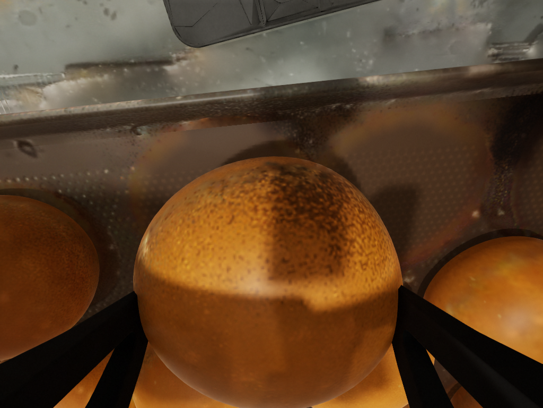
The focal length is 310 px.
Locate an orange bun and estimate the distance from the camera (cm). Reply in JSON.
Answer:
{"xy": [257, 282], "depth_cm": 8.0}

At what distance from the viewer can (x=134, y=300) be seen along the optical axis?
97 mm

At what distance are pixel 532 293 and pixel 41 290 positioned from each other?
246mm

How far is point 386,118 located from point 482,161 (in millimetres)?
66

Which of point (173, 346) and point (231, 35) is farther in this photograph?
point (231, 35)

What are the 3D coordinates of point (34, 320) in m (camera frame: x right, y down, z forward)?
(-0.113, 0.055, 0.148)

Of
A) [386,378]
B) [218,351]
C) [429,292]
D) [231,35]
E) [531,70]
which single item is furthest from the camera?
[231,35]

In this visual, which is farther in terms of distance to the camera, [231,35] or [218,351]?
[231,35]

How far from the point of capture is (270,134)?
16.6cm

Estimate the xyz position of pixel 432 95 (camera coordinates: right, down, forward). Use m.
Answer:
(0.083, -0.055, 0.159)

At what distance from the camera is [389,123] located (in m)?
0.167

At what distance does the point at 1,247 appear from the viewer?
0.450ft

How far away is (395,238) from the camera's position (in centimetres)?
20.2

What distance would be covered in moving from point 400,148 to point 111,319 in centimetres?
16.0

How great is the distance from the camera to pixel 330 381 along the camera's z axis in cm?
9.1

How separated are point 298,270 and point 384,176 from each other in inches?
4.81

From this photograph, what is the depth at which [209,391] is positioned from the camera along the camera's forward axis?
9.6cm

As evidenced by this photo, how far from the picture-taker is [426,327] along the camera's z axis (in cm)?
8.1
